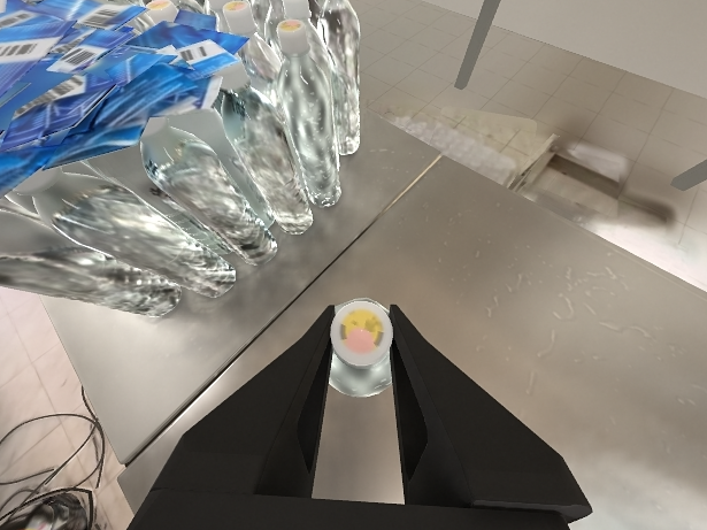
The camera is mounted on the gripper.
Q1. Figure out the depth difference between the clear water bottle at 315,159 and the closer unlabelled bottle at 217,209
Reply in plain English.
A1. 7.6 centimetres, approximately.

Q2. Please determine whether point 492,140 is closer to the camera than point 86,212. Reply YES or NO.
A2. NO

Q3. Can you measure the clear water bottle at 315,159 to the unlabelled bottle at 217,209? Reply in plain English.
A3. It comes to 15.2 centimetres.

Q4. Point 110,224 to point 72,282, how far? Reply in plain English.
A4. About 10.3 centimetres.

Q5. Depth estimate for point 309,1, please. Reply in plain English.
A5. Depth: 31.0 centimetres.

